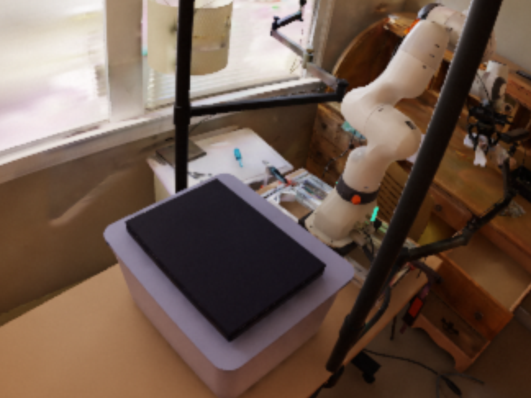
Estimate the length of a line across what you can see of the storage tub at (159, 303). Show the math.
True size ≈ 40.1 cm
Edges: (155, 328), (286, 216)
Apparent size = sqrt((286 - 155)^2 + (328 - 216)^2) = 172 px
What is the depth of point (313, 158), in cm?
215.6
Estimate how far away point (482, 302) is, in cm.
123.1
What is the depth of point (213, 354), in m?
0.708
